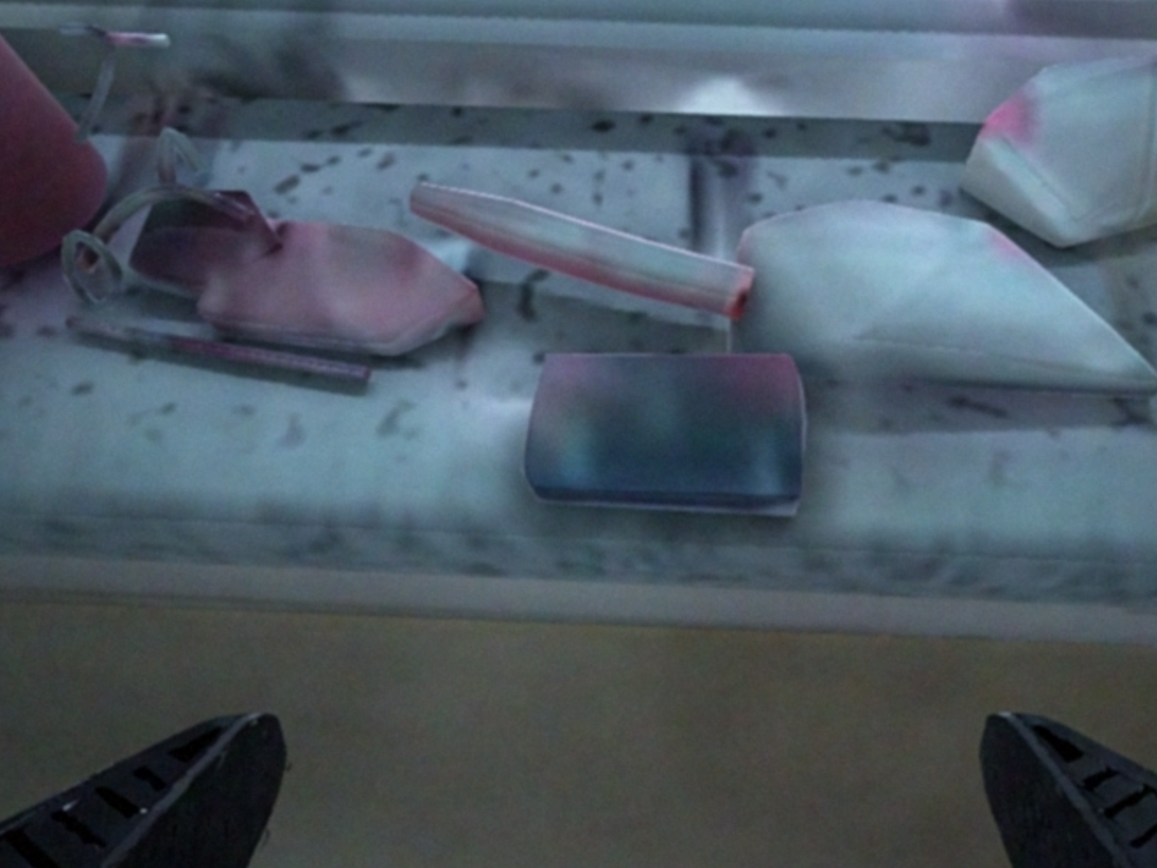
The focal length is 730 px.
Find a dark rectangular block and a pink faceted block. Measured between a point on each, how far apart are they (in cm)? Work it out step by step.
Dark rectangular block: pixel (636, 441), depth: about 15.1 cm
Pink faceted block: pixel (222, 268), depth: about 17.4 cm
Offset across the image: about 10.7 cm
Depth offset = 17.4 - 15.1 = 2.3 cm
Distance = sqrt(offset across the image^2 + depth offset^2) = sqrt(10.7^2 + 2.3^2) = 10.9 cm
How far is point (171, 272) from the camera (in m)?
0.17
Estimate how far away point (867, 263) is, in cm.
15.9
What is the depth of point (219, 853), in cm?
7.2
